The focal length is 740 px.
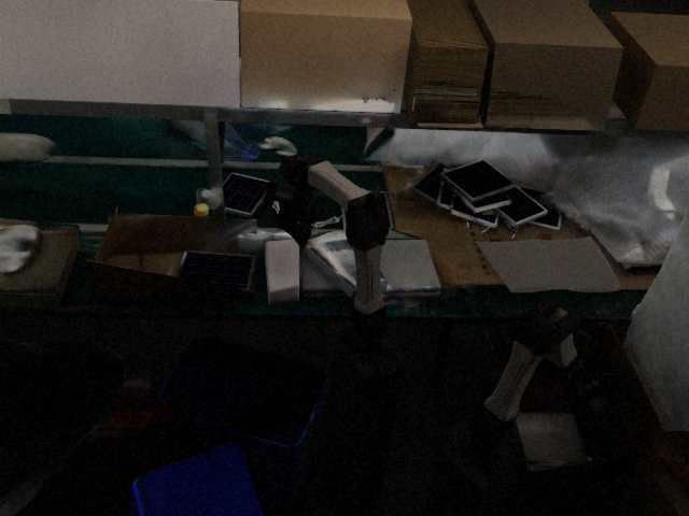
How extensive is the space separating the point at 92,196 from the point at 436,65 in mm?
1255

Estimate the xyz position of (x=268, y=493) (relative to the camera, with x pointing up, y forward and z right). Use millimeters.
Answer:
(-767, 2418, -246)

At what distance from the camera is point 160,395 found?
234.3 centimetres

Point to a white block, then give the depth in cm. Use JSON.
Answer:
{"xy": [287, 273], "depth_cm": 217.4}

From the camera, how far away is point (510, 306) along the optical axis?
7.324 feet

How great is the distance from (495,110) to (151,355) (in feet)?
5.463

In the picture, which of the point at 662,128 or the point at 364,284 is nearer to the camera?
the point at 364,284

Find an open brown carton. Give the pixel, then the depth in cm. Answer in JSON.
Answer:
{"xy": [136, 241], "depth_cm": 228.3}

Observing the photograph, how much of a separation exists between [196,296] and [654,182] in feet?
4.826

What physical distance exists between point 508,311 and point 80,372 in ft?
4.036

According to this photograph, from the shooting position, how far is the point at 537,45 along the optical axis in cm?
206.3

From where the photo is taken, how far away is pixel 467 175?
2.594 meters

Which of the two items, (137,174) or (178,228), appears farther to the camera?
(137,174)

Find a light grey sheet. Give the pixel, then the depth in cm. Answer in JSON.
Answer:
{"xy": [540, 260], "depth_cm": 238.5}

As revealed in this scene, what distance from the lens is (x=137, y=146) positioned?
2.790 m

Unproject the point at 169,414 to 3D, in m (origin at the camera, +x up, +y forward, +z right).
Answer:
(-0.475, 2.258, -0.531)

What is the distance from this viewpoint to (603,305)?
89.24 inches

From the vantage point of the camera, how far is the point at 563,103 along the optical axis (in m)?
2.181

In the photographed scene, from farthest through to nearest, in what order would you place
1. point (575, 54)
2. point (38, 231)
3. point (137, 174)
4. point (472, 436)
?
point (137, 174), point (38, 231), point (575, 54), point (472, 436)

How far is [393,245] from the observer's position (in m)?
2.354
